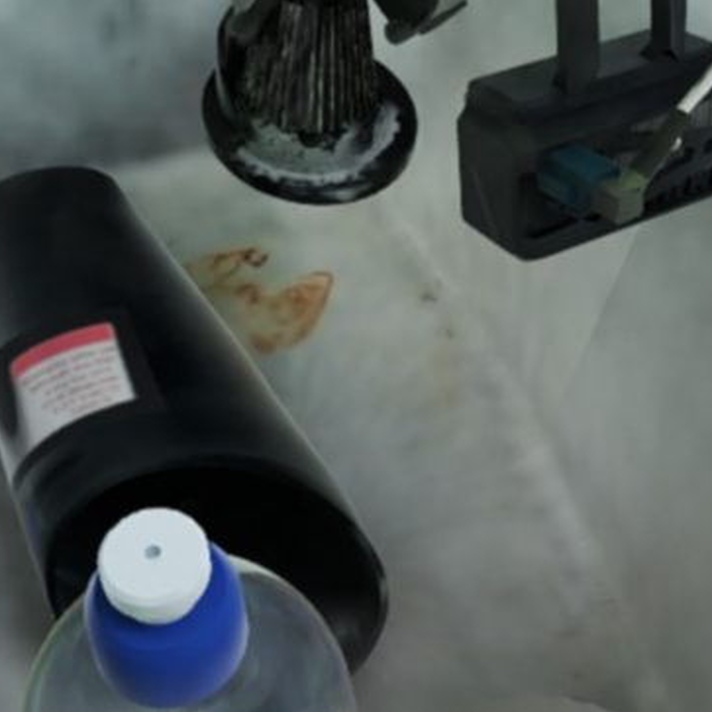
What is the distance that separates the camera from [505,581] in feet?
1.327

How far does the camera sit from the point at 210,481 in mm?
427

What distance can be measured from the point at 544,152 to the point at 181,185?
0.297 m

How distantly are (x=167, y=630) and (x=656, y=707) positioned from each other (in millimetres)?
258

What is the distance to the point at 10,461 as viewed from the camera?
1.133 ft

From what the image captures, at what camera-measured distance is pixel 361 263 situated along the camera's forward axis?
50.2cm

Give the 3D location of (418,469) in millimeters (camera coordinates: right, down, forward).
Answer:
(25, 46, 435)

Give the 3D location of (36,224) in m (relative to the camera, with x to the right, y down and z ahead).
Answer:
(-0.119, -0.049, 0.402)

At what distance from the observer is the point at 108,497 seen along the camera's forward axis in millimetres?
416

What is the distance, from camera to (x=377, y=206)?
1.710 feet

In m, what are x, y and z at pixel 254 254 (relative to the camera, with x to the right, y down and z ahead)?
(-0.048, -0.047, 0.504)

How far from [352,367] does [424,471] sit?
0.059 metres

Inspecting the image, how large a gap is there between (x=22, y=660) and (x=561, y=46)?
0.275 m

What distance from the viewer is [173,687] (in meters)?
0.165

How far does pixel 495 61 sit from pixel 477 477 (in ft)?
0.528

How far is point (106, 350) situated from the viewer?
0.348m

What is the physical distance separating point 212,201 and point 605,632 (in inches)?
10.35

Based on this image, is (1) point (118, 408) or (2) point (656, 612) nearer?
(1) point (118, 408)

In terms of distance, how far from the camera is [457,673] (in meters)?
0.382
